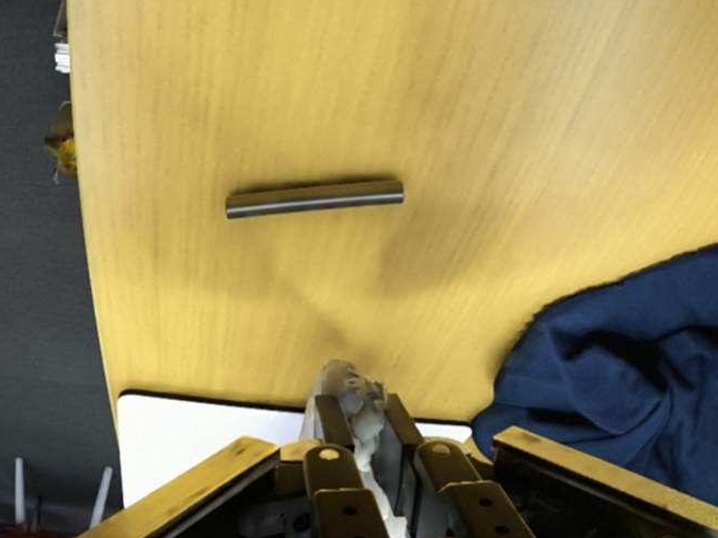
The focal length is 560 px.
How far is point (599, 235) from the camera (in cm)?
19.6
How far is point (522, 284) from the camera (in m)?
0.218
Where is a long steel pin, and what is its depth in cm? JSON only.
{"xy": [359, 198], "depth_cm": 17.5}
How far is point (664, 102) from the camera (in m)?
0.147
